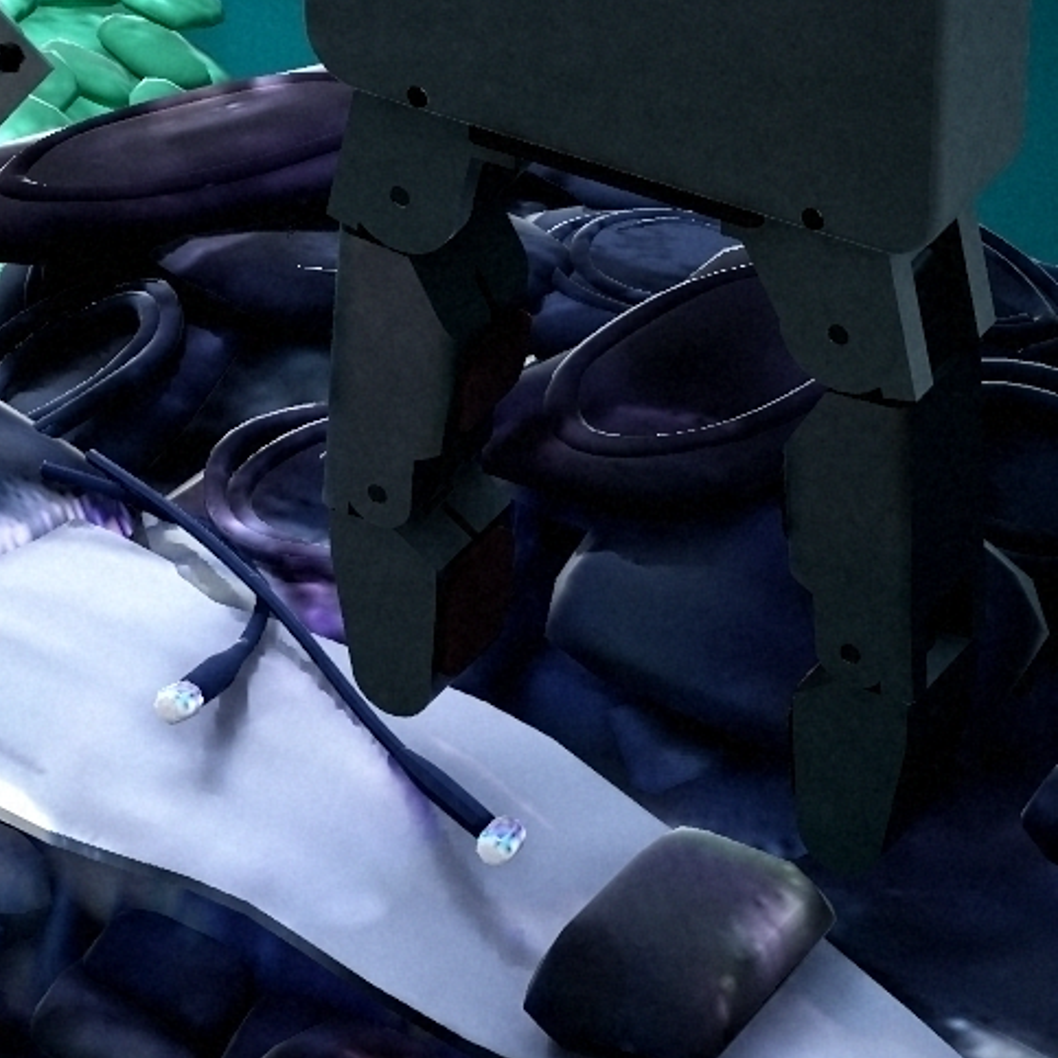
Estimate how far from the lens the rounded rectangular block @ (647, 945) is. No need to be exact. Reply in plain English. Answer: The depth is 1.8 m.
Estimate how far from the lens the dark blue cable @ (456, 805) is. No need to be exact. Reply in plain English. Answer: The depth is 1.8 m.
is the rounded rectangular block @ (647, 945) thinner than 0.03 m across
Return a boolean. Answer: false
